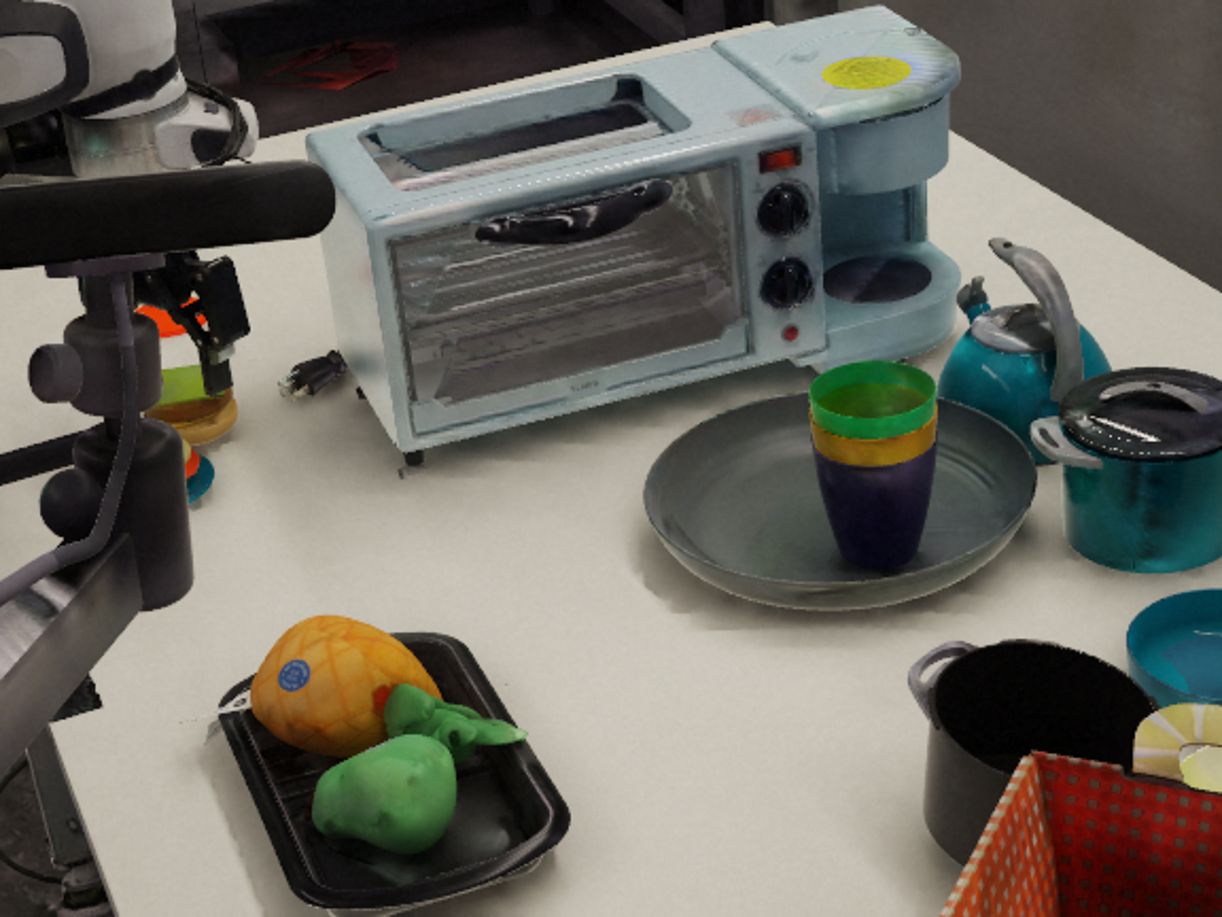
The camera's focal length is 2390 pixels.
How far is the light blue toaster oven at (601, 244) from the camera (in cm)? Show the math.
Real span ≈ 44.0 cm
Endpoints: (331, 304), (941, 170)
Apparent span = sqrt((941 - 331)^2 + (304 - 170)^2) = 625 px
Distance = focal length * real span / apparent span = 2390 * 44.0 / 625 = 168.3 cm
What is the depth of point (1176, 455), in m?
1.413
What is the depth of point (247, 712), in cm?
140.2
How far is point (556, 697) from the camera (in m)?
1.414
